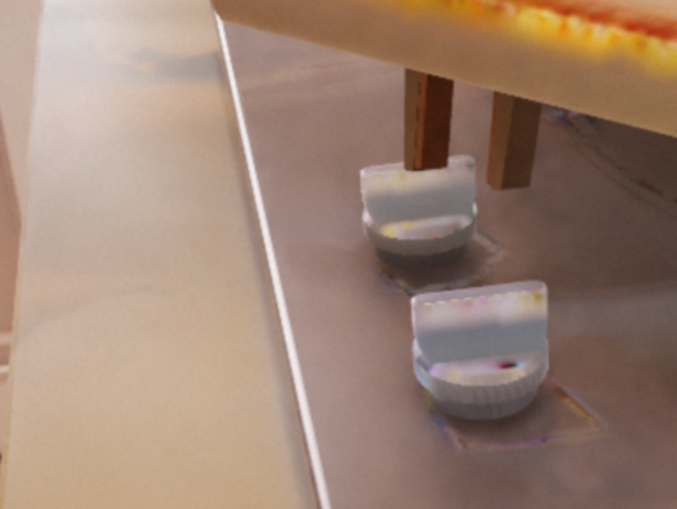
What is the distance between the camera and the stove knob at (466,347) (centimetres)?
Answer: Roughly 43.9 centimeters
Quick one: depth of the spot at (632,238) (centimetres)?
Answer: Roughly 52.7 centimeters
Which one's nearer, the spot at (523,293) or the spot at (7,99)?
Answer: The spot at (523,293)
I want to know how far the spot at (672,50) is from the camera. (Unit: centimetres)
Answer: Roughly 30.8 centimeters
